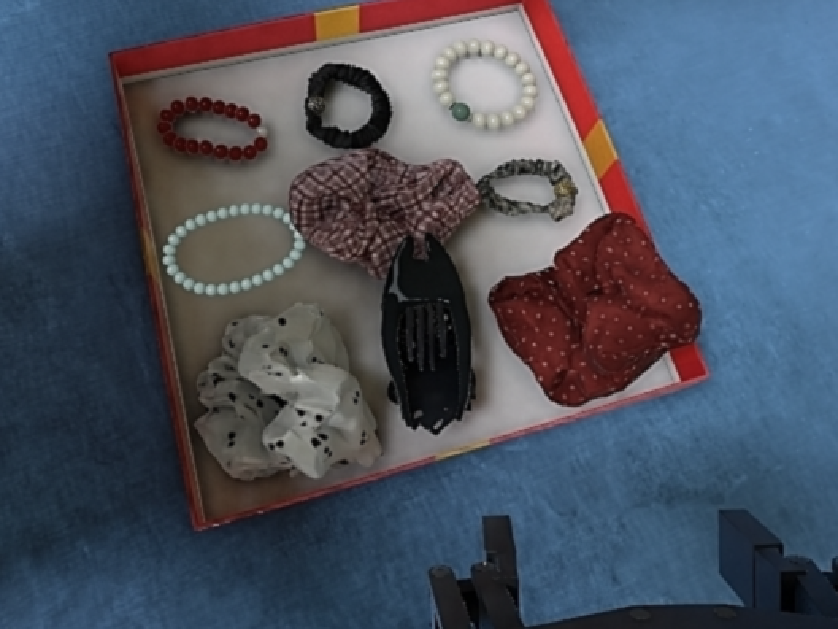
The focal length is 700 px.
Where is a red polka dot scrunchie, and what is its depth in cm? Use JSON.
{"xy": [567, 340], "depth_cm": 35.7}
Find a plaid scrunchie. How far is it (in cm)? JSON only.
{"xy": [365, 186], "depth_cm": 38.0}
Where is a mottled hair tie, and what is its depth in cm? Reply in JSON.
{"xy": [561, 183], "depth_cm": 41.4}
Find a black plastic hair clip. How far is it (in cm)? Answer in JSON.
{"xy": [430, 389], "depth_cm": 35.2}
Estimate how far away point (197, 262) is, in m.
0.389
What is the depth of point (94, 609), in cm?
32.5
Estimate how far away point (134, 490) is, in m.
0.346
